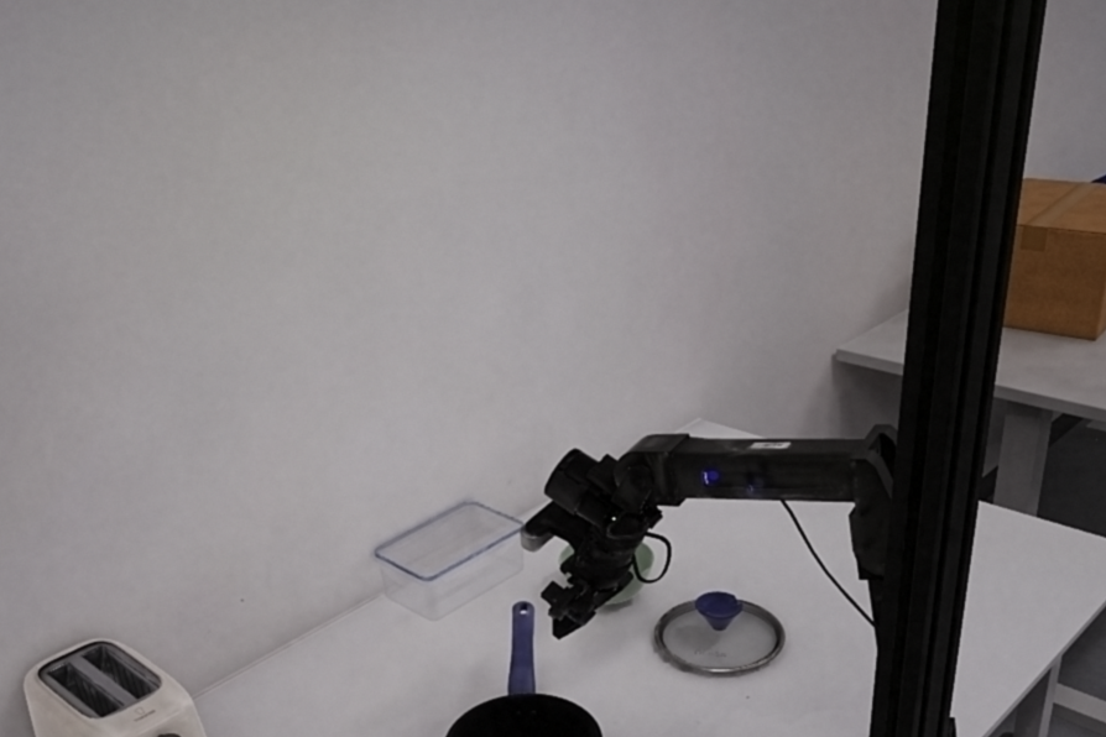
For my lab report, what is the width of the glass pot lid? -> 0.17 m
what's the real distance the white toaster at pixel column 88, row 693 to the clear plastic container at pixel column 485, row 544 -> 0.57 m
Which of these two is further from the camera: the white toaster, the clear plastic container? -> the clear plastic container
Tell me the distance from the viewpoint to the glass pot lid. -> 1.49 m
